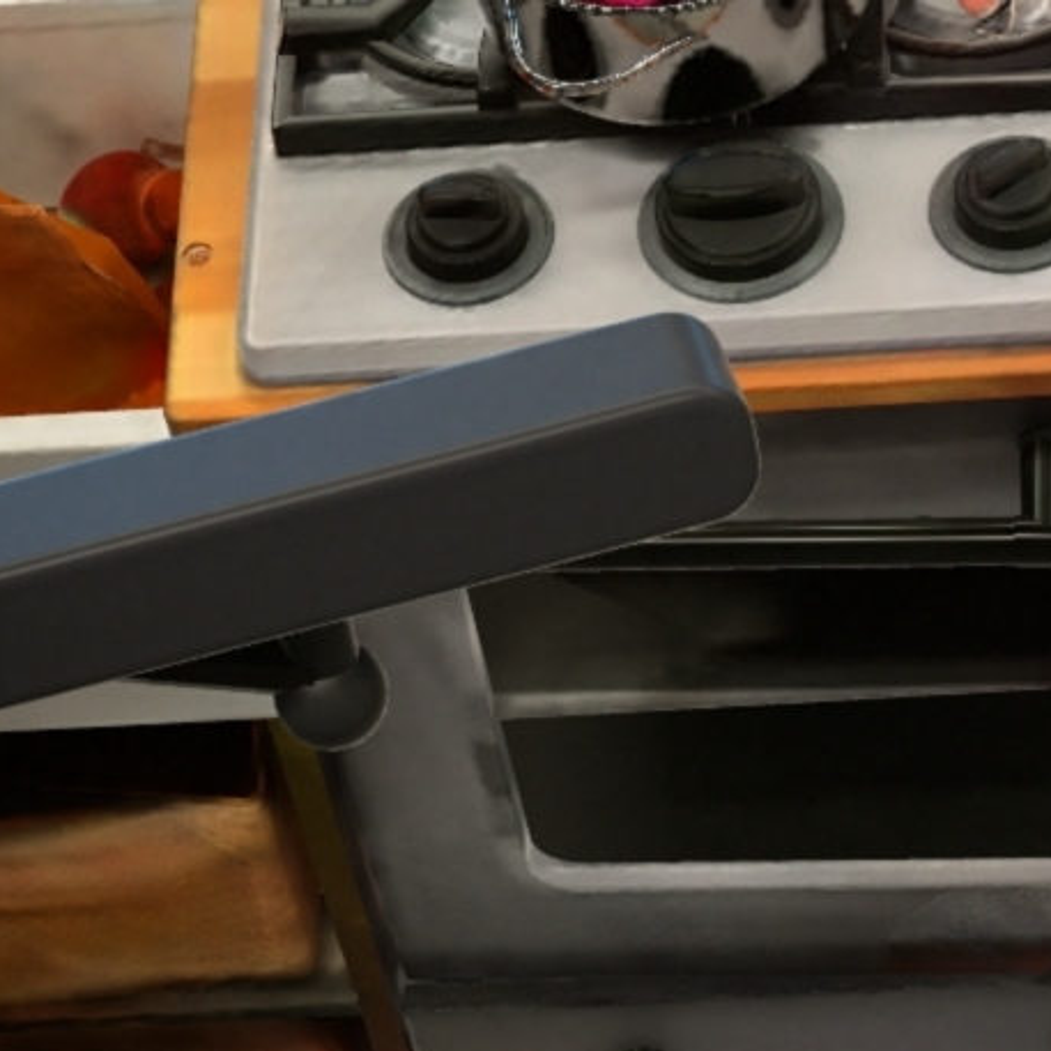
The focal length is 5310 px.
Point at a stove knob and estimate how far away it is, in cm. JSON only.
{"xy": [730, 235], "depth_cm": 152.6}
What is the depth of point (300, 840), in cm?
182.0
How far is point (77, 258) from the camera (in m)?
1.53
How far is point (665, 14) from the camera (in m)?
1.48
